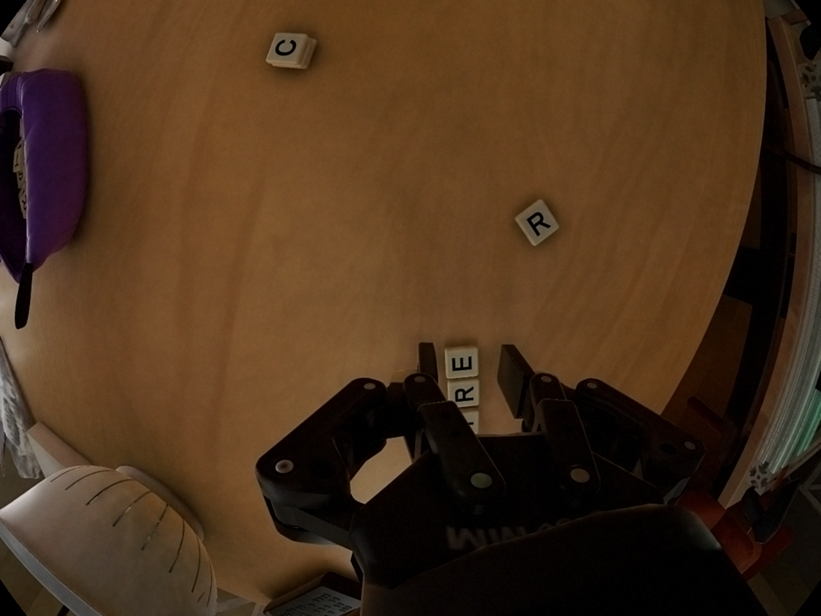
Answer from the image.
Operator: Closer to the TCP: point <238, 72> or point <199, 244>?
Robot: Point <199, 244>
Operator: Looking at the gripper, is point <145, 102> off to its left or its right?
Robot: Left
Operator: If the hand keeps moving straight where it points, how far until the fingertips are level with point <145, 102>?
Robot: About 2.3 centimeters
Operator: Looking through the gripper camera, what's the vertical distance between the gripper's aim line and point <145, 102>?
Robot: 16.1 centimeters up
